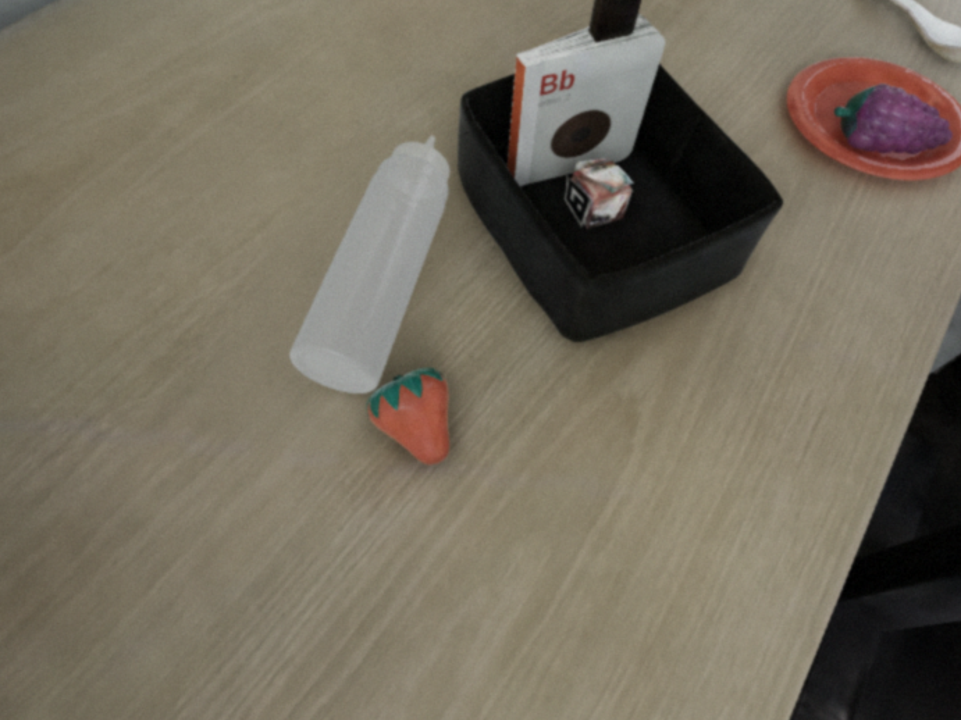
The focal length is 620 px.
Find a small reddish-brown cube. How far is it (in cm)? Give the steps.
Location: (584, 193)
Edge pixels: (566, 200), (631, 180)
Size in pixels = sqrt((631 - 566)^2 + (200 - 180)^2) = 68 px
Physical size: about 4.5 cm
Depth = focal length * physical size / size in pixels = 620 * 4.5 / 68 = 41.0 cm
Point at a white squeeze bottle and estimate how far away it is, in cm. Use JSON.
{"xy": [372, 289], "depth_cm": 33.9}
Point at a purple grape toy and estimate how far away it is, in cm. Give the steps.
Location: (897, 131)
Edge pixels: (835, 116), (948, 121)
Size in pixels = sqrt((948 - 835)^2 + (121 - 116)^2) = 113 px
Physical size: about 7.7 cm
Depth = focal length * physical size / size in pixels = 620 * 7.7 / 113 = 42.2 cm
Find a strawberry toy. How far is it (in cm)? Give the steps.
Location: (404, 412)
Edge pixels: (368, 416), (447, 416)
Size in pixels = 447 - 368 = 79 px
Physical size: about 4.1 cm
Depth = focal length * physical size / size in pixels = 620 * 4.1 / 79 = 32.2 cm
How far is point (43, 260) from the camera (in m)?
0.408
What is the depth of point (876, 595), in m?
0.844
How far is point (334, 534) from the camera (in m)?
0.320
